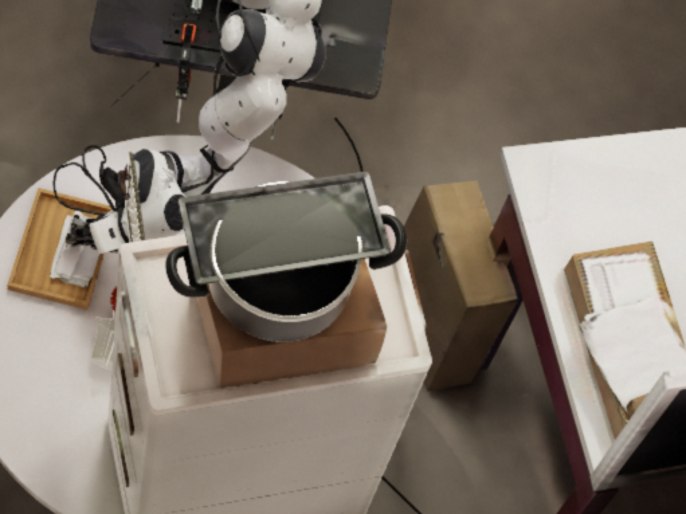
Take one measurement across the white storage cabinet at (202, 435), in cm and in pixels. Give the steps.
Real size ≈ 53.5 cm
Opposite edges: (108, 402), (372, 496)
Size in the image = √((372 − 108)² + (496 − 402)²) = 280 px
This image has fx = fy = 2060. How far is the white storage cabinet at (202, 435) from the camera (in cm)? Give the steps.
Depth = focal length × real size ÷ size in the image = 2060 × 53.5 ÷ 280 = 393.6 cm
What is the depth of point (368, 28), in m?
4.276
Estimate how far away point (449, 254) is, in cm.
467.3
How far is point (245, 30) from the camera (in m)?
3.751
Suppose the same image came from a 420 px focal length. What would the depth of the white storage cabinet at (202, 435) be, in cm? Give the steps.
Depth = focal length × real size ÷ size in the image = 420 × 53.5 ÷ 280 = 80.2 cm
